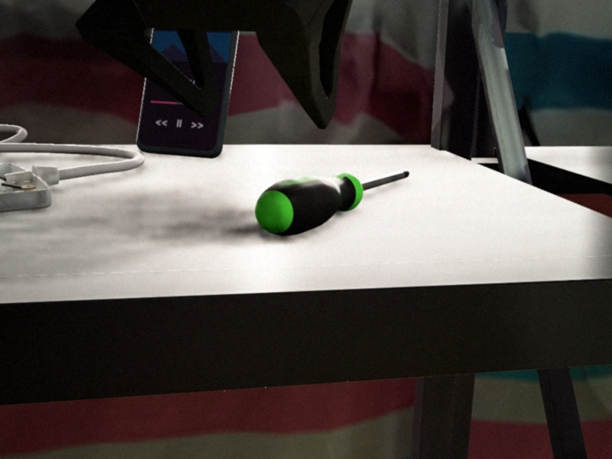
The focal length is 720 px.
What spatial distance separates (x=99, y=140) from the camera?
657mm

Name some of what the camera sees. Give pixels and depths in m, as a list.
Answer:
- white power cable (133, 156): 0.535 m

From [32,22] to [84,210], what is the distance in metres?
0.29

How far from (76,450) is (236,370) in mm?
488

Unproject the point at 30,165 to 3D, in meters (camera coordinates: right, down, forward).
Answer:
(-0.202, -0.047, 0.532)

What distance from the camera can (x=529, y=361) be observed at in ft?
1.02

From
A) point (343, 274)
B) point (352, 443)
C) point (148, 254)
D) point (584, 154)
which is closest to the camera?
point (343, 274)

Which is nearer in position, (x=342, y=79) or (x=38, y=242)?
(x=38, y=242)

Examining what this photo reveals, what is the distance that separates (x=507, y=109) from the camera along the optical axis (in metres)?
0.60

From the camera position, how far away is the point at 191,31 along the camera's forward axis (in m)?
0.34

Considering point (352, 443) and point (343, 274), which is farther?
point (352, 443)

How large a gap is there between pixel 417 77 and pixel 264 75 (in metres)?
0.15

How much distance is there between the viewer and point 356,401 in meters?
0.74

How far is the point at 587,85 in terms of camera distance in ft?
2.35

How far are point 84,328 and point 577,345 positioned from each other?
0.673 feet

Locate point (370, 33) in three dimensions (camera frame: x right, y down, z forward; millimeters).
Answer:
(59, -180, 661)

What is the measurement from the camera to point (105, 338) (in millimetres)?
272

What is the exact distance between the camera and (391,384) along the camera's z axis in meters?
0.76
